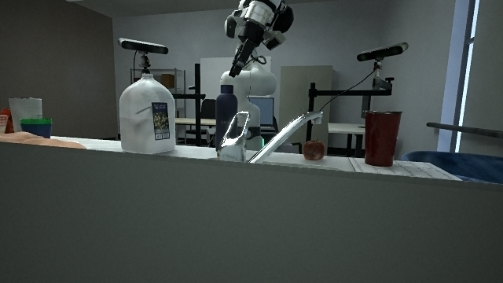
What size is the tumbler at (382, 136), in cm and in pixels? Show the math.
Actual size ≈ 14.0 cm
Edges: (381, 166), (383, 112)
Apparent size = sqrt((383 - 381)^2 + (166 - 112)^2) = 54 px
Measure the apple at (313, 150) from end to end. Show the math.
Actual size ≈ 6.2 cm
Edges: (303, 150), (325, 150)
Apparent size = 325 - 303 = 22 px
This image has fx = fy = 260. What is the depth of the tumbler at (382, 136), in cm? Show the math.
Depth = focal length * actual size / apparent size = 260 * 14.0 / 54 = 67.4 cm
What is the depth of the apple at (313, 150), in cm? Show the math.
Depth = focal length * actual size / apparent size = 260 * 6.2 / 22 = 73.3 cm
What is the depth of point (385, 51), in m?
0.902
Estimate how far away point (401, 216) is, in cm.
20.0
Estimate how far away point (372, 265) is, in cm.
21.1
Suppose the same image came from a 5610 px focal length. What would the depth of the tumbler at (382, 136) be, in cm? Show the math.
Depth = focal length * actual size / apparent size = 5610 * 14.0 / 54 = 1454.4 cm
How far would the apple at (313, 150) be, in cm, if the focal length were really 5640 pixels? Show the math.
Depth = focal length * actual size / apparent size = 5640 * 6.2 / 22 = 1589.5 cm
